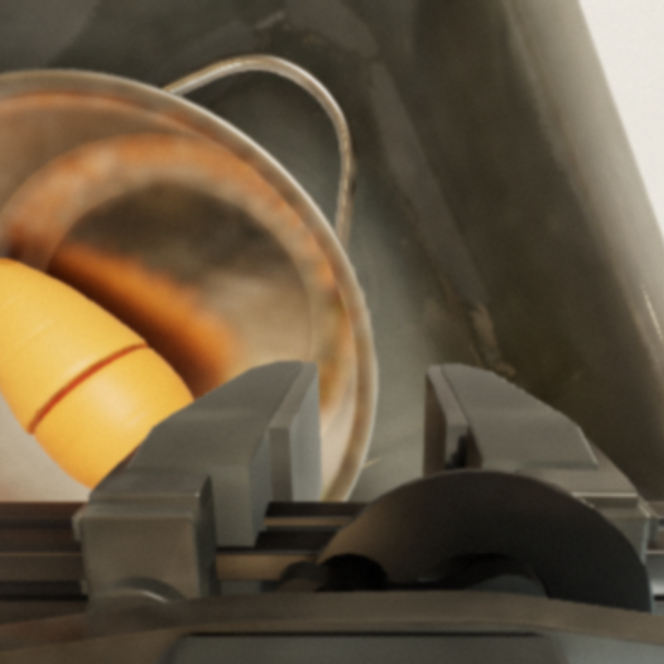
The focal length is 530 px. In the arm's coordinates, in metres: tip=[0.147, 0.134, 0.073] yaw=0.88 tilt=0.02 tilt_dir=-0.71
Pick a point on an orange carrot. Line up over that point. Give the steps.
Orange carrot: at (52, 340)
Where the gripper would land: (372, 392)
Offset right in the picture ≈ -0.078 m
Offset up in the picture ≈ 0.005 m
Picture right, in the arm's axes = (cos(yaw), sin(yaw)) = (cos(0.88), sin(0.88)) = (0.637, 0.771)
Picture up, in the arm's axes = (-sin(yaw), cos(yaw)) = (-0.771, 0.637)
Move = offset right × picture right + offset up × picture up = -0.078 × (0.637, 0.771) + 0.005 × (-0.771, 0.637) = (-0.054, -0.057) m
Target = tip + move = (0.147, 0.134) + (-0.054, -0.057) = (0.093, 0.077) m
Length of the move = √((-0.054)² + (-0.057)²) = 0.079 m
Lined up to begin with (within 0.02 m)? 0.079 ≥ 0.02, so no
